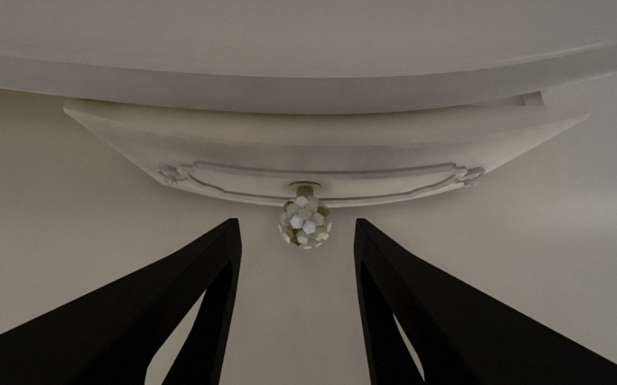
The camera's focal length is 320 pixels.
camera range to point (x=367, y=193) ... 147 mm.
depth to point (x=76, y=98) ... 106 mm.
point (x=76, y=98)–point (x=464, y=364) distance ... 128 mm.
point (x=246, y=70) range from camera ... 81 mm.
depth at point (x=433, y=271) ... 64 mm.
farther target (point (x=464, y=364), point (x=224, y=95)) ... Point (x=224, y=95).
